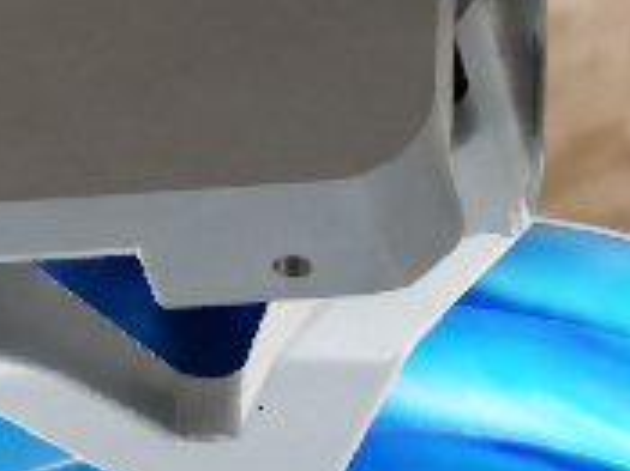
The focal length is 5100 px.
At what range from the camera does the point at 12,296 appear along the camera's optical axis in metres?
0.38

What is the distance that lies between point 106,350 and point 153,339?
0.76 inches

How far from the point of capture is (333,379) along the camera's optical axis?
381 millimetres

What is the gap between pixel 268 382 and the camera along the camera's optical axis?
38.3 cm

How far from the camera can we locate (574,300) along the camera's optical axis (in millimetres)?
399

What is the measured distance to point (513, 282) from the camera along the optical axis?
1.314 ft

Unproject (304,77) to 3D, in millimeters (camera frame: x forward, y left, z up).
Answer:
(304, 1, 9)

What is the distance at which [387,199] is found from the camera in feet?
0.99

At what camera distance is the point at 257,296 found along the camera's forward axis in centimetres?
31.0

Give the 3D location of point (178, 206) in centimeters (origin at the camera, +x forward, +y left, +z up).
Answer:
(30.2, 0.8, 0.2)

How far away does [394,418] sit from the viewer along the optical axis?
40.9cm

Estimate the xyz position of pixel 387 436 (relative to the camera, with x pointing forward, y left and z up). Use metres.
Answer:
(0.409, -0.006, -0.016)

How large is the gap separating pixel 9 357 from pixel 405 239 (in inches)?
3.00

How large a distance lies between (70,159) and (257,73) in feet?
0.04

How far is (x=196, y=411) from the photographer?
1.298ft
